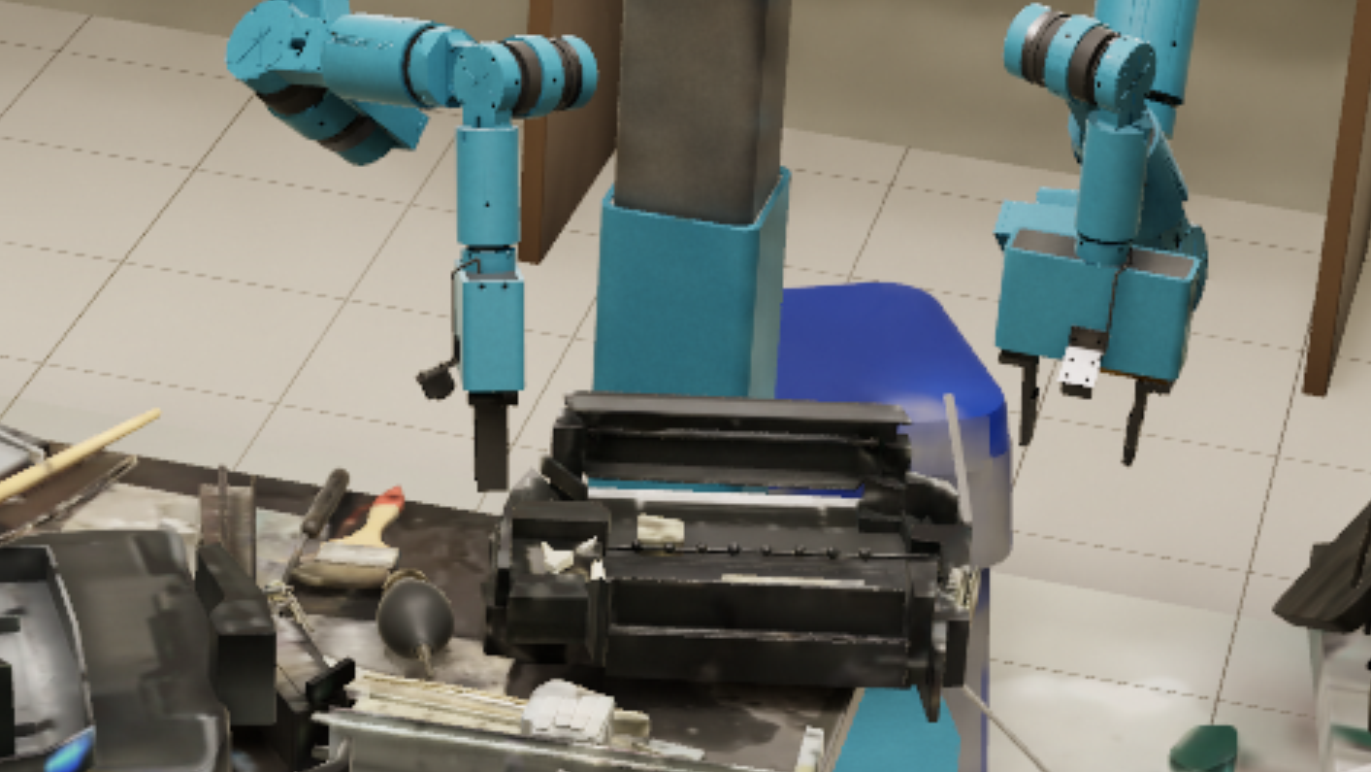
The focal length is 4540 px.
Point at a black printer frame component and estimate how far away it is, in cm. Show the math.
Position in the image: (636, 601)
Edges: (503, 506), (980, 572)
Size in pixels = sqrt((980 - 503)**2 + (572 - 506)**2) = 482 px
True size ~ 37.9 cm
Depth = focal length * true size / size in pixels = 4540 * 37.9 / 482 = 357.0 cm
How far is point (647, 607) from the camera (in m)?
3.417
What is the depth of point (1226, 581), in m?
5.151
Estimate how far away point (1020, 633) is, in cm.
501.7
